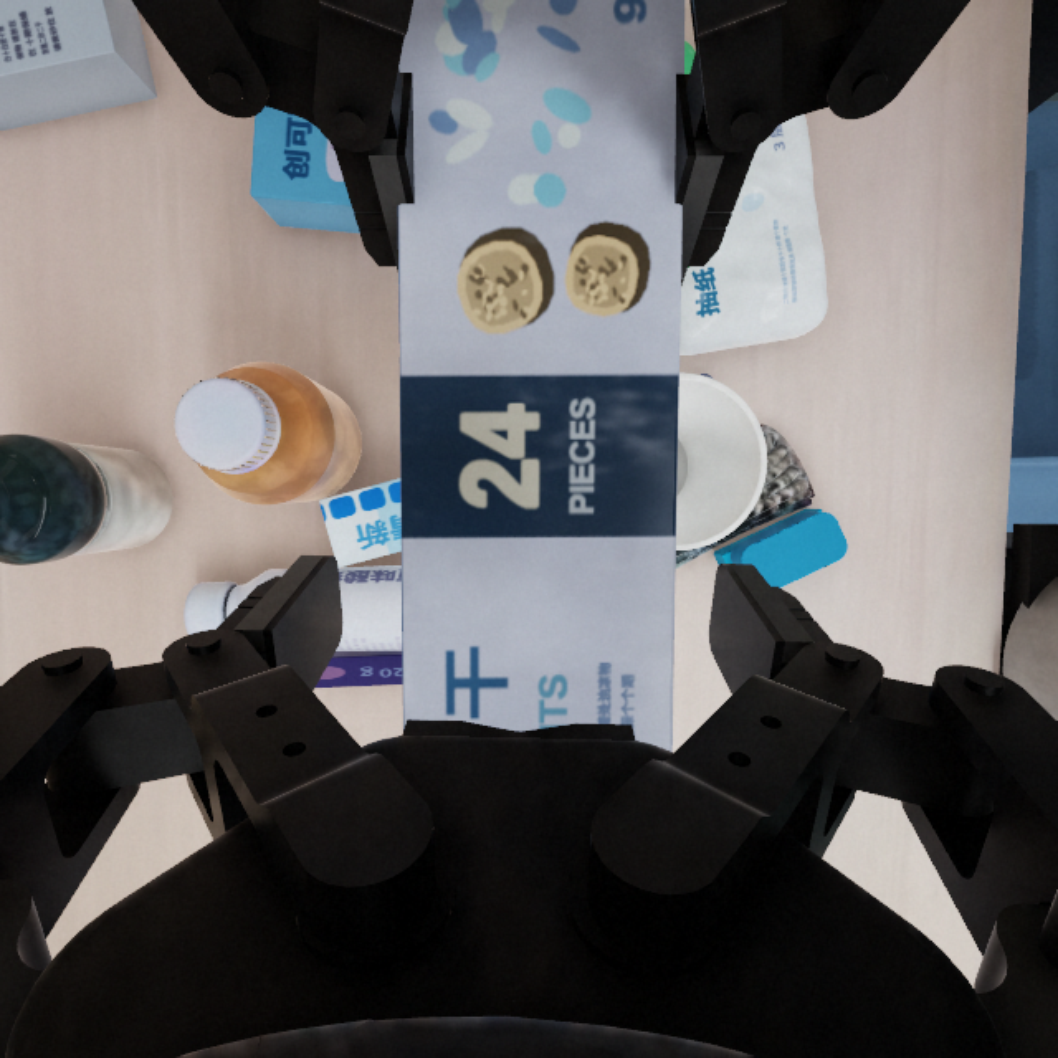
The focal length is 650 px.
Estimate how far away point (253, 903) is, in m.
0.061
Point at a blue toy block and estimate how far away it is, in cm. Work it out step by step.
Location: (824, 536)
Edges: (769, 525), (795, 580)
Apparent size = sqrt((795 - 769)^2 + (580 - 525)^2) = 61 px
Physical size: about 3.6 cm
Distance from the camera = focal length * physical size / apparent size = 650 * 3.6 / 61 = 38.4 cm
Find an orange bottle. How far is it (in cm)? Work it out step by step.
Location: (329, 445)
Edges: (268, 504), (298, 371)
Apparent size = sqrt((298 - 268)^2 + (504 - 371)^2) = 136 px
Physical size: about 6.7 cm
Distance from the camera = focal length * physical size / apparent size = 650 * 6.7 / 136 = 32.0 cm
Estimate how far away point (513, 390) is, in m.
0.129
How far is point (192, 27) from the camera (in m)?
0.096
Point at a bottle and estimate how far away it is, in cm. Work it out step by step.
Location: (151, 509)
Edges: (119, 448), (124, 548)
Apparent size = sqrt((124 - 119)^2 + (548 - 448)^2) = 100 px
Physical size: about 5.7 cm
Distance from the camera = focal length * physical size / apparent size = 650 * 5.7 / 100 = 37.0 cm
